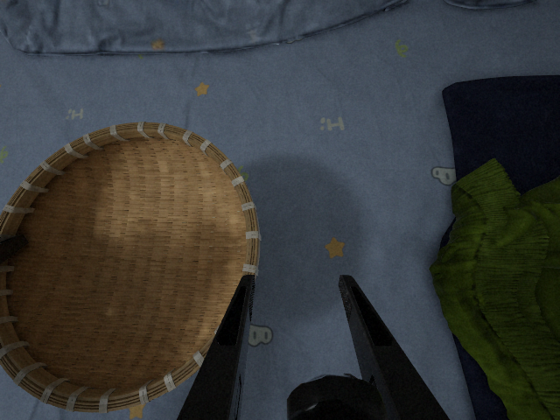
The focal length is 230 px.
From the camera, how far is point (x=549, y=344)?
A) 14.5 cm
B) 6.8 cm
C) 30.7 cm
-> C
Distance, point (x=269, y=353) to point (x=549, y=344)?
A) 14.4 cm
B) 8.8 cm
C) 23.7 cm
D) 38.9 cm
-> D
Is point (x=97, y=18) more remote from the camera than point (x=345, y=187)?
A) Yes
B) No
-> A
